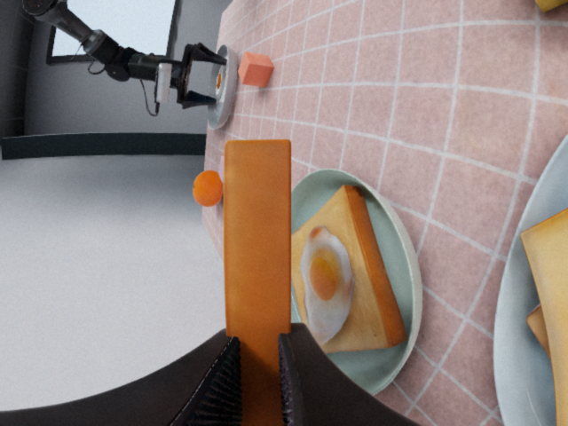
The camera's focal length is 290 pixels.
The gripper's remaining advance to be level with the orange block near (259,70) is 269mm.
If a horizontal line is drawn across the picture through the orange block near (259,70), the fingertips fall below it.
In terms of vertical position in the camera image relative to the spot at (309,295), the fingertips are further down.
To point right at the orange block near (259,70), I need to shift 25mm to the left and 207mm up.
